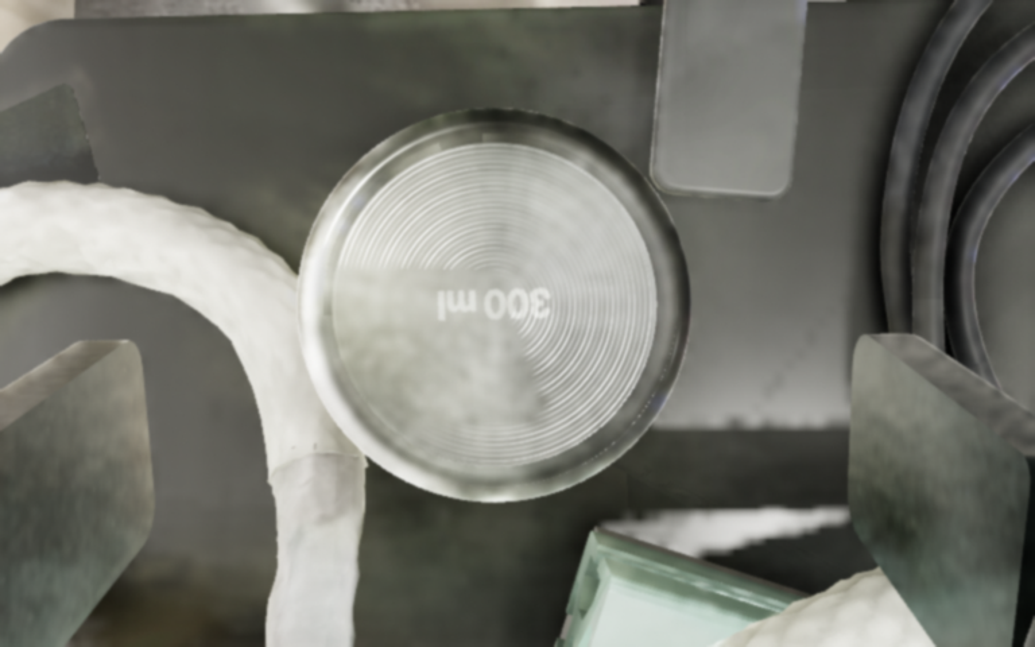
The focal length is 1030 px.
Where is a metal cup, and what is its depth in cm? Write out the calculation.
Location: (519, 341)
Opposite edges: (296, 304), (691, 304)
Apparent span = 691 - 296 = 395 px
Physical span ≈ 5.5 cm
Distance from the camera = focal length × physical span / apparent span = 1030 × 5.5 / 395 = 14.3 cm
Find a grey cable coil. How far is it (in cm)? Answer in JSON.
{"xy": [935, 295], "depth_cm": 20.3}
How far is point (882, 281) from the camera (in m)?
0.21
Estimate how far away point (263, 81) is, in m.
0.21
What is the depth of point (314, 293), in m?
0.14
